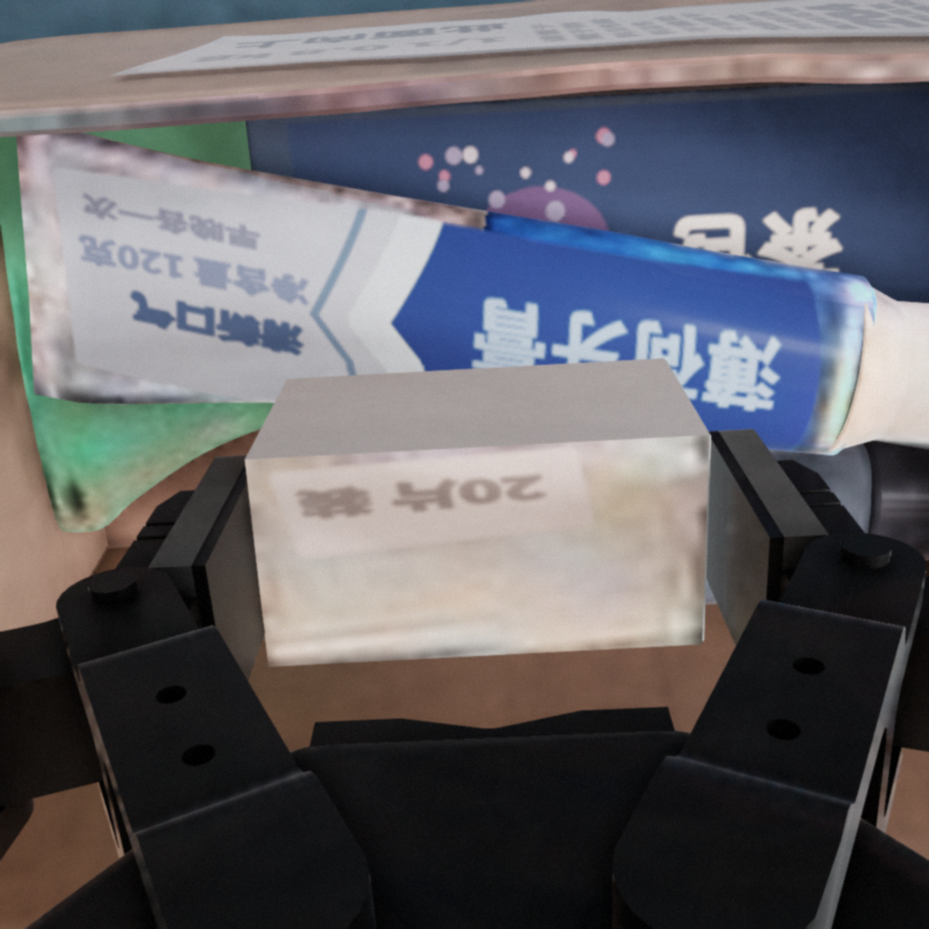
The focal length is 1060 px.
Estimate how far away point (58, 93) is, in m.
0.151
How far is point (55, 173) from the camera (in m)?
0.222
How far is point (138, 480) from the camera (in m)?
0.266
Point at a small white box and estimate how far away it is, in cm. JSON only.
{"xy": [568, 540], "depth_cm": 14.2}
